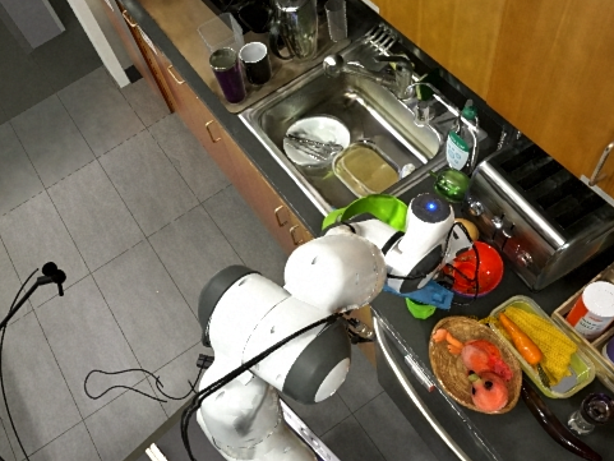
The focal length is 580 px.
* **more distant: the dish soap bottle at (460, 142) or the spot at pixel (171, 44):** spot at pixel (171, 44)
* **depth at the curved silver handle at (479, 460) (meters):** 1.39
* **the spot at pixel (45, 447) or the spot at pixel (506, 156) in front:** spot at pixel (506, 156)
* **range to the spot at pixel (599, 84) (meters):** 0.85
* **front-most of the spot at pixel (550, 247), the spot at pixel (208, 342):** spot at pixel (208, 342)
* **viewer distance to the spot at pixel (106, 324) (meters):** 2.47
